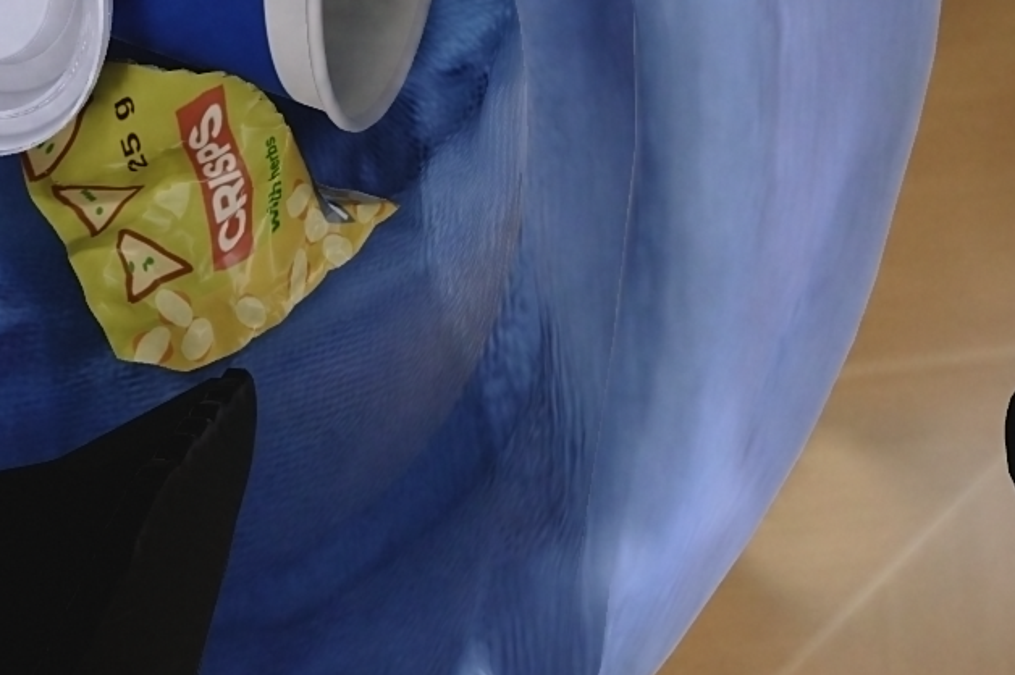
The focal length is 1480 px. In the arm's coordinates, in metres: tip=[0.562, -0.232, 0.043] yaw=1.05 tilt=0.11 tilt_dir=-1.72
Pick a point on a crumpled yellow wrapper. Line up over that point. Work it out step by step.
Crumpled yellow wrapper: pixel (185, 217)
Going straight down, the gripper lands at: (630, 343)
Error right in the image ≈ -0.106 m
Error up in the image ≈ -0.055 m (as if seen from straight overhead; perspective puts the point's pixel above the landing spot)
Image right, in the arm's axes = (cos(yaw), sin(yaw)) = (cos(1.05), sin(1.05)) = (0.498, 0.867)
Image up, in the arm's axes = (-sin(yaw), cos(yaw)) = (-0.867, 0.498)
Move = error right × image right + error up × image up = -0.106 × (0.498, 0.867) + (-0.055) × (-0.867, 0.498) = (-0.005, -0.119) m
New position = tip + move = (0.562, -0.232) + (-0.005, -0.119) = (0.557, -0.351) m
Distance to move = √((-0.005)² + (-0.119)²) = 0.119 m
Lined up already (within 0.02 m)? 0.119 ≥ 0.02, so no
